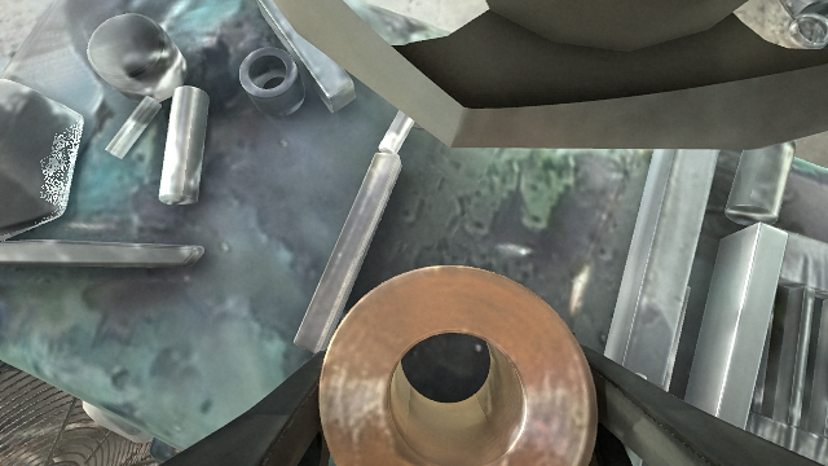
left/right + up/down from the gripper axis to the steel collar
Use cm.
6.2 centimetres to the left, then 5.9 centimetres up.
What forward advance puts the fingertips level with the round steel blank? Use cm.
About 7.5 centimetres.
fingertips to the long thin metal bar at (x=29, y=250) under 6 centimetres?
No.
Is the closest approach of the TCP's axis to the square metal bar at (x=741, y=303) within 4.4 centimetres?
No.
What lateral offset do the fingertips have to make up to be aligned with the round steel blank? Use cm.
10.2 centimetres to the left.
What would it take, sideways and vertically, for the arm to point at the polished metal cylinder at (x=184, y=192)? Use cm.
8.3 centimetres to the left, then 2.7 centimetres up.
